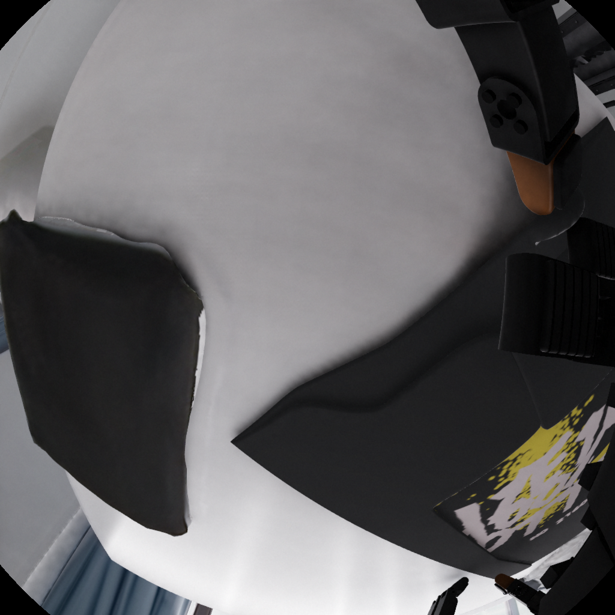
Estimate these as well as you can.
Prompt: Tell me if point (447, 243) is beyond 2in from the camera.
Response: Yes

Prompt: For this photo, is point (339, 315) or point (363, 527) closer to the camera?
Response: point (339, 315)

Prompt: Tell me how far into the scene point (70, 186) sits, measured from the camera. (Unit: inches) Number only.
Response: 4.5

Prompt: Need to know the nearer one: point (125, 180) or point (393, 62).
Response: point (393, 62)

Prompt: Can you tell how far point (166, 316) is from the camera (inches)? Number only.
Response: 4.6

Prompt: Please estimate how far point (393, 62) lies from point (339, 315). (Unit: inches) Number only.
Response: 4.6

